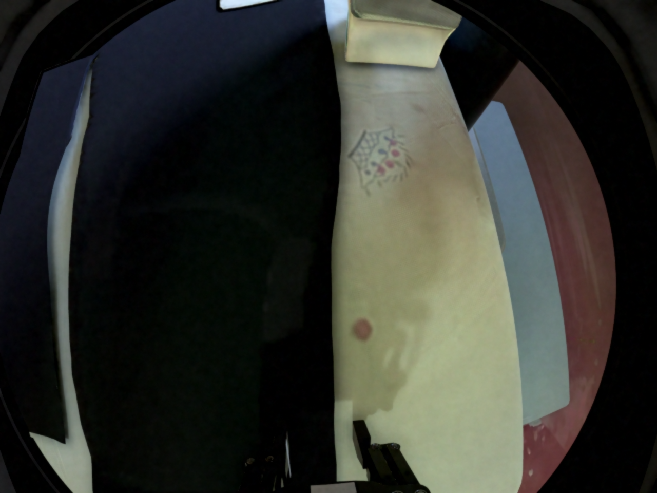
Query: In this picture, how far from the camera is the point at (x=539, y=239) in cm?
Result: 107.7 cm.
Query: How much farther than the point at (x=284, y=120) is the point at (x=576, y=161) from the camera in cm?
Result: 98.0 cm.
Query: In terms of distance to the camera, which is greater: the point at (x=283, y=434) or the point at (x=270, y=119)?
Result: The point at (x=270, y=119).
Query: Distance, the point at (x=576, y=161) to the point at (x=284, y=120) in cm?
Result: 163.2 cm.
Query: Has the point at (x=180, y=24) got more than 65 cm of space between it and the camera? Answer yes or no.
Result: No.
